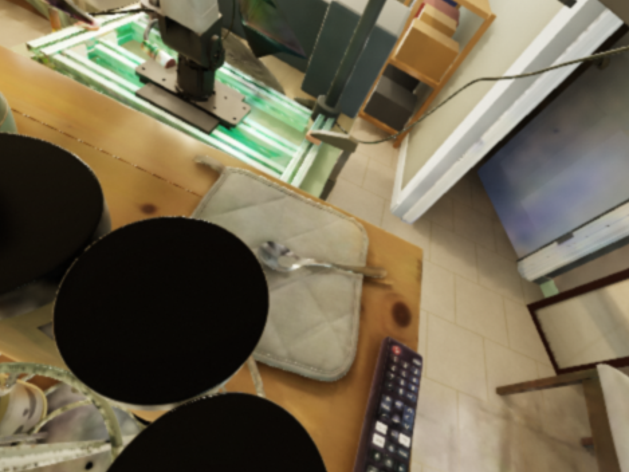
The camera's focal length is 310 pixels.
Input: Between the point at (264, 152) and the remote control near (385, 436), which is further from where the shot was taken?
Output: The point at (264, 152), it's more distant.
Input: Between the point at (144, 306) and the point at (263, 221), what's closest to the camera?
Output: I'd say the point at (144, 306).
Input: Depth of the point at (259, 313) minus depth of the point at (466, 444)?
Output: Just about -1.17 meters.
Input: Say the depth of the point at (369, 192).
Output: 1.85 meters.
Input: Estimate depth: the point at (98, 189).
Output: Approximately 0.08 meters.
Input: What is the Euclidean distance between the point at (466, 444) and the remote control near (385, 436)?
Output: Approximately 1.28 meters.
